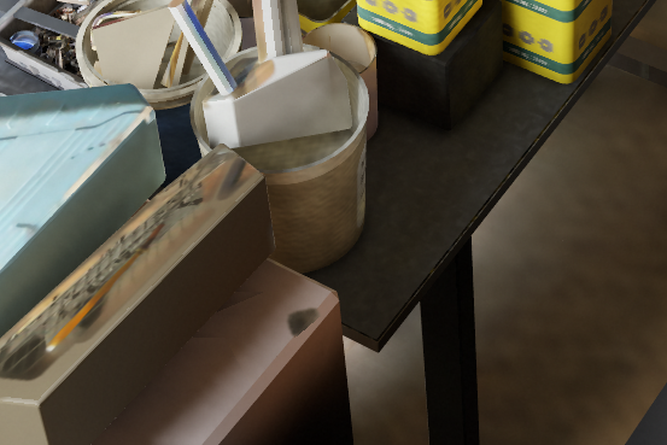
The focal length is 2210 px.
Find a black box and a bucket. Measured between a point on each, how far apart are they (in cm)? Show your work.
Black box: at (411, 72), depth ≈ 279.1 cm
Bucket: at (320, 164), depth ≈ 254.3 cm
Difference in the image plane ≈ 15.6 cm
Depth difference = 279.1 - 254.3 = 24.8 cm
Total distance = √(difference in the image plane² + depth difference²) = √(15.6² + 24.8²) = 29.3 cm
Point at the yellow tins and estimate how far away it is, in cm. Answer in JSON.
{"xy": [538, 7], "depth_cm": 280.7}
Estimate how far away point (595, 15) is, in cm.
285.1
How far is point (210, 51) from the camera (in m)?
2.516
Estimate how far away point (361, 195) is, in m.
2.669
